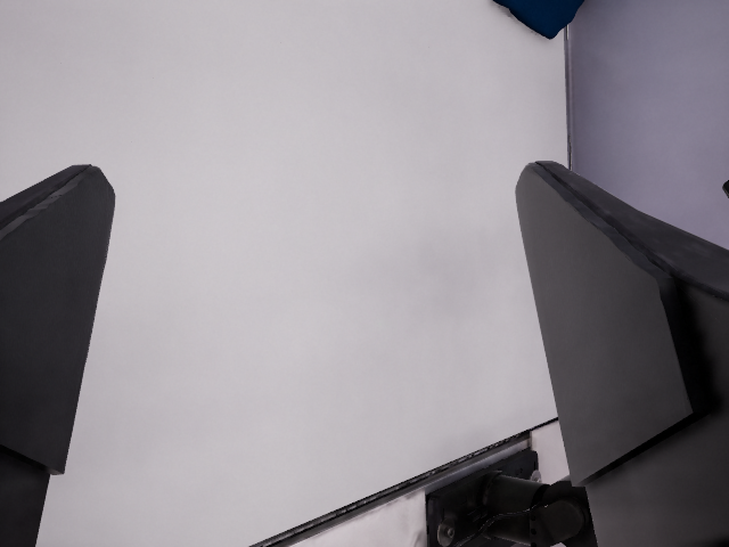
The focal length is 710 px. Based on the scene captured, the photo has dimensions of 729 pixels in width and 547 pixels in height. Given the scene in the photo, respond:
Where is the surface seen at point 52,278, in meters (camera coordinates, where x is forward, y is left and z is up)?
(0.123, 0.054, -0.001)

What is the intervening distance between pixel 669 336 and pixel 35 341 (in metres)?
0.097

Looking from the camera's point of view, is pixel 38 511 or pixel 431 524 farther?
pixel 431 524

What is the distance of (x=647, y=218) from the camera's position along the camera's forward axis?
0.356ft

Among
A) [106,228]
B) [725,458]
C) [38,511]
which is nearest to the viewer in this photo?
[725,458]

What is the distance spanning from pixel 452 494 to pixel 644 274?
63.9 centimetres

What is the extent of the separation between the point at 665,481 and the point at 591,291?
0.100 ft

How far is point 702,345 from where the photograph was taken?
0.083 metres

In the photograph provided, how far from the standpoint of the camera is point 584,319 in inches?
4.58

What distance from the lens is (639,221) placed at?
0.352ft

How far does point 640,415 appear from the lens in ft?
0.318

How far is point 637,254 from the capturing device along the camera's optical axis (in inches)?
3.82

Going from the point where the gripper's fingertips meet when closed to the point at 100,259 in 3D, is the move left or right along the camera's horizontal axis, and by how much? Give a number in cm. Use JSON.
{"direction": "left", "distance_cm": 4.4}

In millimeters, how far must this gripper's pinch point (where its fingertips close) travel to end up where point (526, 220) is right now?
46

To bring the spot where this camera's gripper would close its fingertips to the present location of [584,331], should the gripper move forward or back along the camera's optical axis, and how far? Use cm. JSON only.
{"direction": "back", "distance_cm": 2.6}

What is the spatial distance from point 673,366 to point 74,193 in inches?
4.15

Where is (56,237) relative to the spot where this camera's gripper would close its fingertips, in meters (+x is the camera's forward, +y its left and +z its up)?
(-0.019, 0.044, -0.017)

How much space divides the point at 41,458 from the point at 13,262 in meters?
0.036

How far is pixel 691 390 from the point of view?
8.3cm

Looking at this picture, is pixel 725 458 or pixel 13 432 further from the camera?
pixel 13 432

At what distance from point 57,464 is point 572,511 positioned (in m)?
0.592

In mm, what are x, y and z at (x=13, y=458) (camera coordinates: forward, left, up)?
(115, 57, -30)

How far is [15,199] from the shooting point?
0.395 feet

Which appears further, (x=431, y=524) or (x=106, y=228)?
(x=431, y=524)

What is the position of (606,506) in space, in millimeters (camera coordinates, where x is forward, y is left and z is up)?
(119, -41, -39)

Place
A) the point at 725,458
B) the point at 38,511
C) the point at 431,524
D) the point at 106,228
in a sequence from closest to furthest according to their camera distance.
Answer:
the point at 725,458
the point at 38,511
the point at 106,228
the point at 431,524

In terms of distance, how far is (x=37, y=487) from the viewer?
4.90 inches
